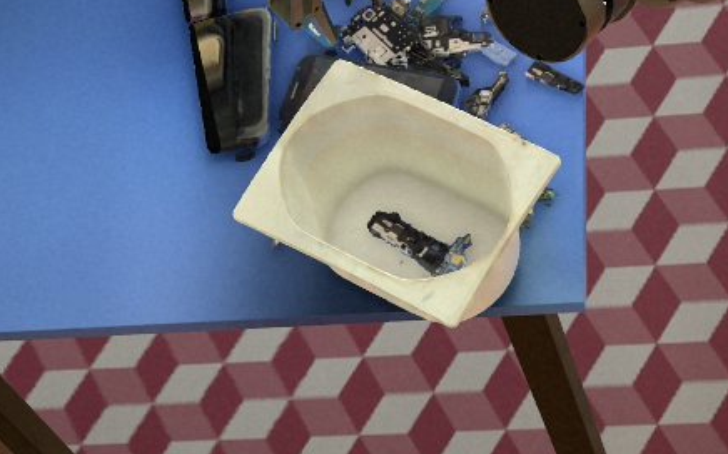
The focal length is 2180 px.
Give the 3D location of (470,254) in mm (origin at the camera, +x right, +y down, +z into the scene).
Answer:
(82, 21, 1705)

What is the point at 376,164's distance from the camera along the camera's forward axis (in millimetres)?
1747

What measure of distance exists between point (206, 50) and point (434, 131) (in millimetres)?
261

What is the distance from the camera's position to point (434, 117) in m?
1.65

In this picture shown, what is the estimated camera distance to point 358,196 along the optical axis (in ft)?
5.74

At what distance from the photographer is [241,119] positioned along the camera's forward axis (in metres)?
1.80

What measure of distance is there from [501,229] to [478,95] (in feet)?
0.40

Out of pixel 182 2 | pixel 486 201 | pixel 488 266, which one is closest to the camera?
pixel 488 266

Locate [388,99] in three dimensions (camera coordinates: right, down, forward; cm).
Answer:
(1.8, -9.7, 167.0)

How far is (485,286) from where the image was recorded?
64.43 inches

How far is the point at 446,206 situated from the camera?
5.671ft

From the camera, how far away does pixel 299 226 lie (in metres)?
1.66

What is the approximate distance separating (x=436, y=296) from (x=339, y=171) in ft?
0.62

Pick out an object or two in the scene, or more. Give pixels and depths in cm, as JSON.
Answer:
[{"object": "phone", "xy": [219, 75], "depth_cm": 182.2}, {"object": "black electronic component", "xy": [439, 256], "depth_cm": 170.4}, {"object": "white plastic tub", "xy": [321, 194], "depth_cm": 172.7}]

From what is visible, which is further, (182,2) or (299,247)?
(182,2)

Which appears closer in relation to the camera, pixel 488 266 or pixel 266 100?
pixel 488 266

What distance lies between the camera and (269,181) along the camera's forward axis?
1658mm

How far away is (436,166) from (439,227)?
0.160ft
